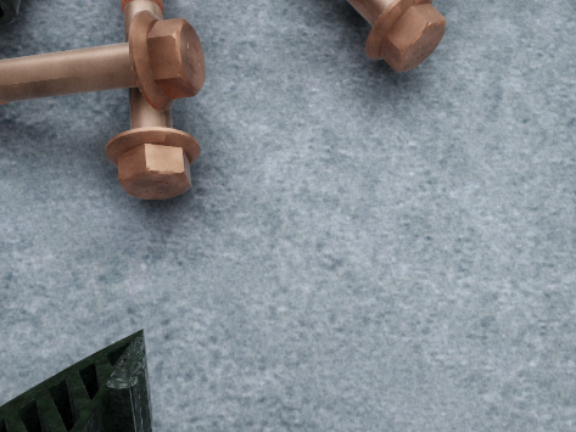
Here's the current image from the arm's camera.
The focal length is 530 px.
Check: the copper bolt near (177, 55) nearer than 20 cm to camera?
Yes

